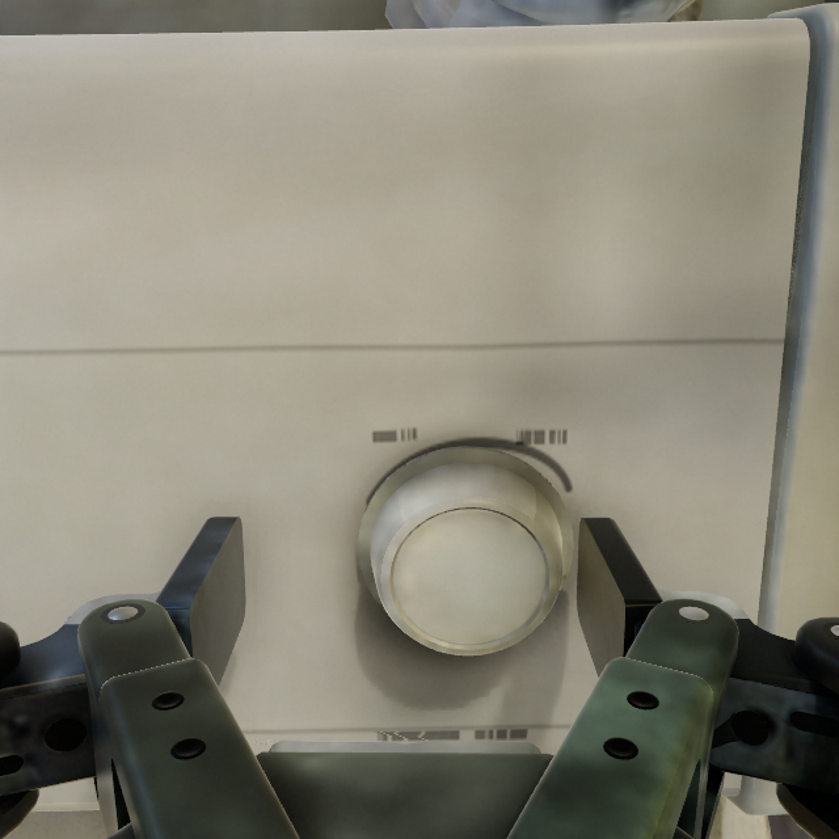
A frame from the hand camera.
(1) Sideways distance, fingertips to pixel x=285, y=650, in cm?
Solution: left 2.8 centimeters
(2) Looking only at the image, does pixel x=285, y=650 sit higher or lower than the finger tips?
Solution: lower
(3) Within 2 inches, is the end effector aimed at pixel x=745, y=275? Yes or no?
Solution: no
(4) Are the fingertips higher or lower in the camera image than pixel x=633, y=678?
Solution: higher
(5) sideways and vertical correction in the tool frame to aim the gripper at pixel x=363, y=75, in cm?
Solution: left 0.8 centimeters; up 9.0 centimeters
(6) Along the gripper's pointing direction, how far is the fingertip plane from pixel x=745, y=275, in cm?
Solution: 0.9 centimeters
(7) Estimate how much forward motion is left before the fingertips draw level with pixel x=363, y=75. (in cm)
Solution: 0.9 centimeters
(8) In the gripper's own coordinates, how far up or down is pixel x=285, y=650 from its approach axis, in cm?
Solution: down 2.7 centimeters
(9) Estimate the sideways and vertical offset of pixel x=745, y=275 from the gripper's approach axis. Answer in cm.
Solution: right 6.5 centimeters; up 5.4 centimeters
